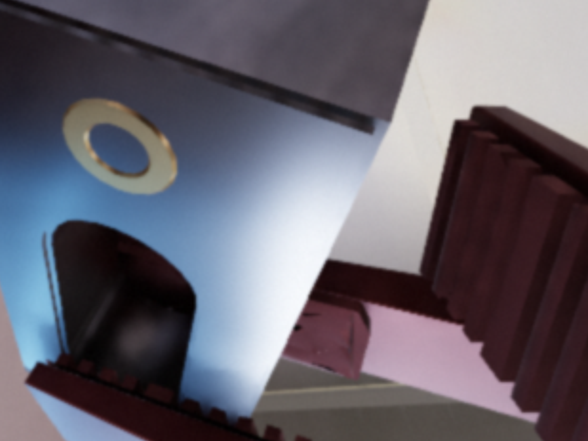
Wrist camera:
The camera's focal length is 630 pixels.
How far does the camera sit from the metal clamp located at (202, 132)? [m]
Roughly 0.049 m.
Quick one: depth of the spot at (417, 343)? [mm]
Somewhere near 105 mm.
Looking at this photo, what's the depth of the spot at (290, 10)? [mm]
Looks like 50 mm.
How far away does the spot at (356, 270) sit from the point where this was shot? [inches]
Roughly 4.1 in.
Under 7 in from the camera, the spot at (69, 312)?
Yes
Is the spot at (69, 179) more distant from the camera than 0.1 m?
No
